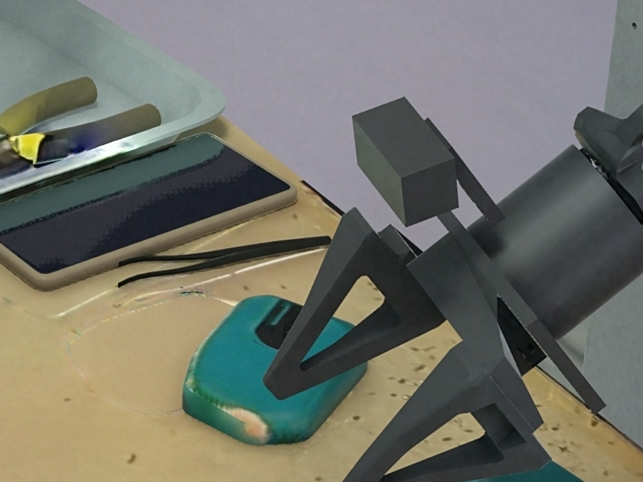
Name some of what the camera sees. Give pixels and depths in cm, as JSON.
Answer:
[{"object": "smartphone", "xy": [74, 244], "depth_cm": 155.2}, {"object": "black tweezers", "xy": [234, 255], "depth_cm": 156.0}]

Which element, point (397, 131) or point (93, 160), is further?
point (93, 160)

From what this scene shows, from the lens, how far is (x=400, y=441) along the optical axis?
1.180 m

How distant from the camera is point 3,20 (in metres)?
1.753

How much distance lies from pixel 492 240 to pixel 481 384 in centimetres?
6.6

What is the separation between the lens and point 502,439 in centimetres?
119.4

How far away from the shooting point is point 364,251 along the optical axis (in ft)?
4.014

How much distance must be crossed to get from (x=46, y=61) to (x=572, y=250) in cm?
59.3

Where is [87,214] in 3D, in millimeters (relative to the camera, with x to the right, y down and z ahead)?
(-119, -13, 1576)

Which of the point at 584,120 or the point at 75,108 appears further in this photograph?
the point at 75,108

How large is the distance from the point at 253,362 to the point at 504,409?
0.988 ft

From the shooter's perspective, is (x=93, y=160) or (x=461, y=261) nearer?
(x=461, y=261)

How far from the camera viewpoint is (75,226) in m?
1.565

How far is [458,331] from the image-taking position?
117.4 cm

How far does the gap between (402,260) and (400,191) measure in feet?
0.338

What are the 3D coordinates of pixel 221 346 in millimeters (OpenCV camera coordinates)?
(-47, 50, 1464)

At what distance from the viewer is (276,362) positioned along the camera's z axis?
4.056ft

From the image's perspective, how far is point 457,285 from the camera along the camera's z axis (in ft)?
3.903
